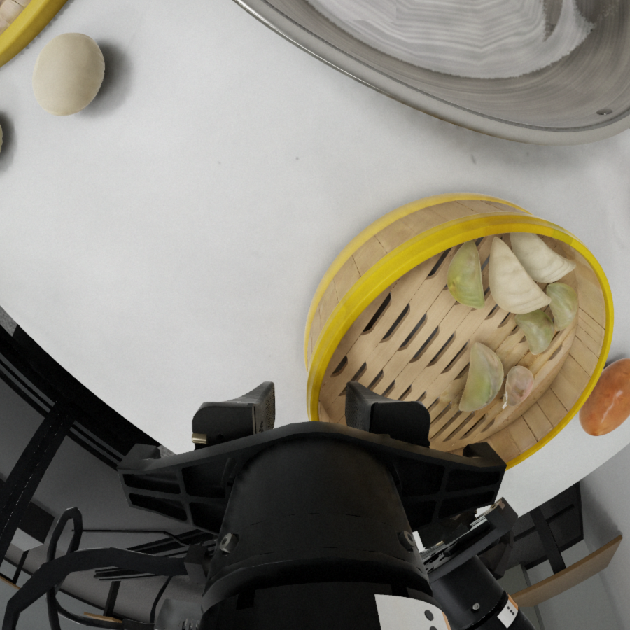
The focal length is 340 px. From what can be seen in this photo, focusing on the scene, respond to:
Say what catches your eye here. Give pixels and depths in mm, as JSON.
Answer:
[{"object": "white dumpling", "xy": [506, 270], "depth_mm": 171}, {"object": "pale green dumpling", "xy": [481, 369], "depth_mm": 201}]

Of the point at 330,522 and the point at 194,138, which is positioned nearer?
the point at 330,522

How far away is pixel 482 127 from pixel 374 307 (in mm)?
118

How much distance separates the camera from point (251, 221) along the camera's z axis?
0.20 meters

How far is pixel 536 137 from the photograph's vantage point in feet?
0.36

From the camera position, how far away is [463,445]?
27.0 centimetres

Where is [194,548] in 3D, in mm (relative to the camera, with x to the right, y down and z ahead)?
(-33, 64, 73)

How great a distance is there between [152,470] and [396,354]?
0.16 meters

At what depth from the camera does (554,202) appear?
192 mm

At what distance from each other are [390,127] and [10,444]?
24.16 inches

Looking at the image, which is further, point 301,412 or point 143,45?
point 301,412

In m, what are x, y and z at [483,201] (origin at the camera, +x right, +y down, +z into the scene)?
(0.099, -0.067, 0.175)

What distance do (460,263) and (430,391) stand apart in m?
0.10

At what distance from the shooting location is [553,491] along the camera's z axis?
1.323ft

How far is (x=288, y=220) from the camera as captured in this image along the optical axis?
19.8 cm

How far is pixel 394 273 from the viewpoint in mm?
146

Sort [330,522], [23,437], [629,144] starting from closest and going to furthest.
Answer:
1. [330,522]
2. [629,144]
3. [23,437]

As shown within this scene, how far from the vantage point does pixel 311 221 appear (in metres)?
0.20
